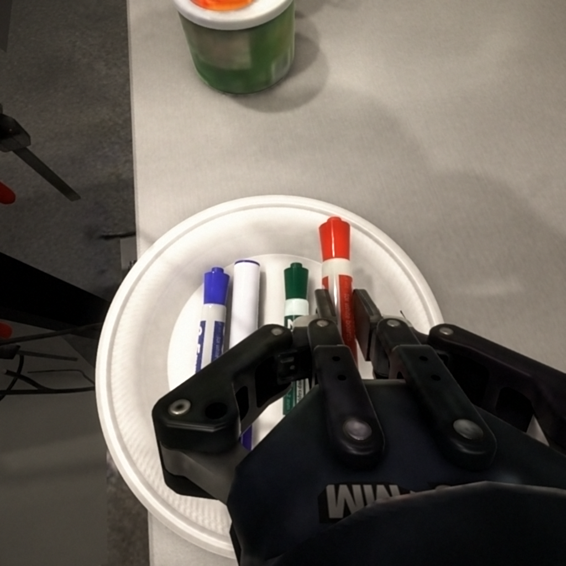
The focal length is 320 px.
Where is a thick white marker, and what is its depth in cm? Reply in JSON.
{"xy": [240, 319], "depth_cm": 21.7}
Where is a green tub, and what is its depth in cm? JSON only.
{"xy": [244, 59], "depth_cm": 26.8}
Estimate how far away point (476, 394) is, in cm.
12.1
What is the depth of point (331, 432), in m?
0.07
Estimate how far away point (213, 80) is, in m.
0.29
